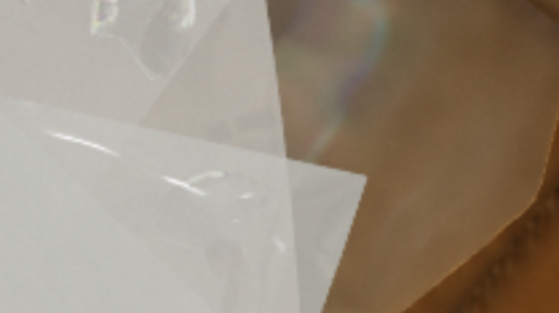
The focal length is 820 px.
(1) hey which is further back, point (x=300, y=132) or point (x=506, y=284)
Solution: Point (x=506, y=284)
(2) What depth would a depth sensor at the camera report for point (x=402, y=76)?
Solution: ~19.1 centimeters
(3) Guess how far point (x=437, y=119) is from the lens.
Solution: ~19.9 centimeters
(4) Tell me the distance between the camera and point (x=514, y=28).
Solution: ~19.8 centimeters
(5) From where this photo was taken, how far away is point (x=472, y=44)?
Solution: ~19.5 centimeters
(6) How far is point (x=506, y=36) from where the picture was taken?
Solution: ~19.7 centimeters
